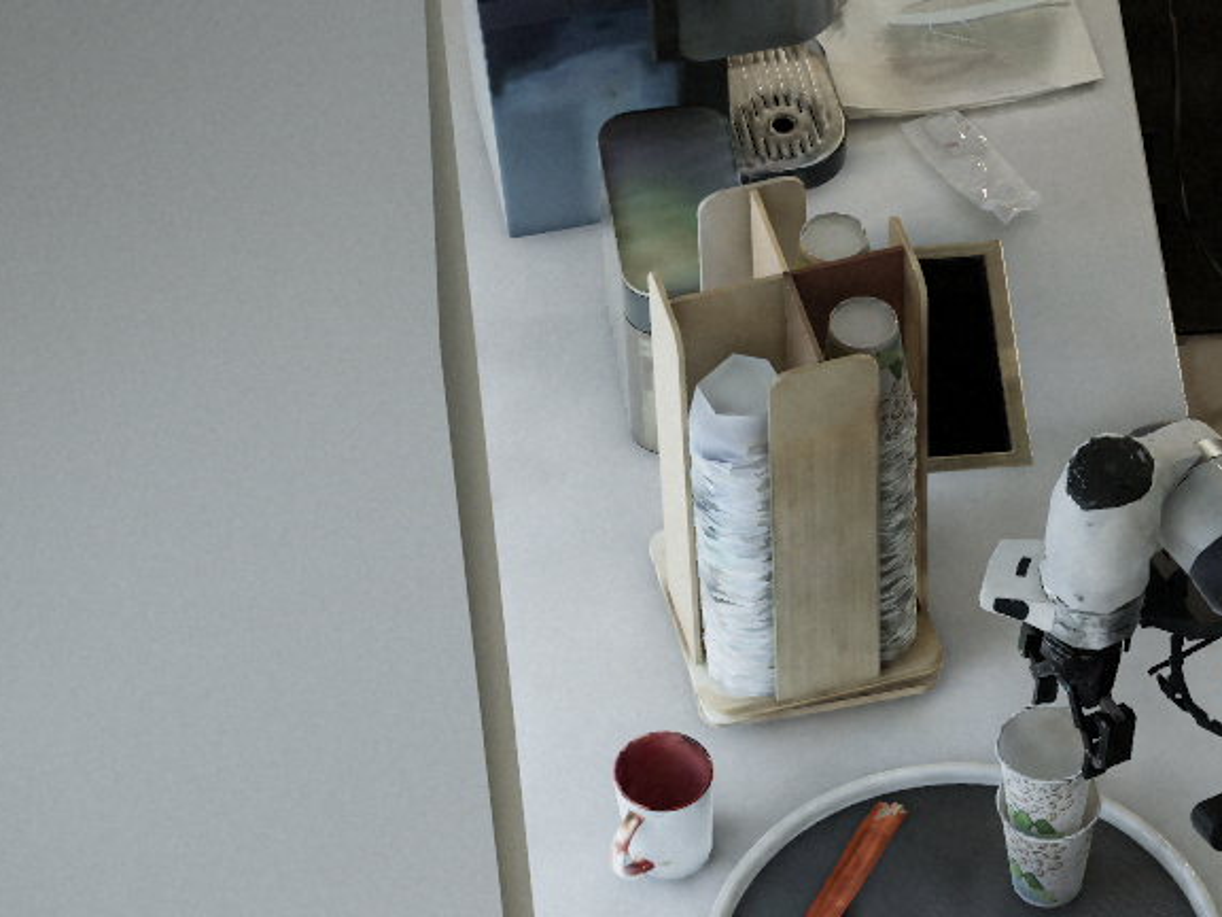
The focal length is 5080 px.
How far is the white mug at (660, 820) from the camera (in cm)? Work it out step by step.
True size ≈ 13.2 cm
Opposite edges: (660, 730), (660, 878)
Apparent size = 878 - 730 = 148 px
Depth = focal length * true size / apparent size = 5080 * 13.2 / 148 = 453.1 cm
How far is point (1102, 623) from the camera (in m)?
4.081
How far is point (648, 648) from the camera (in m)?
4.611
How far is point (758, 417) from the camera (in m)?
4.256
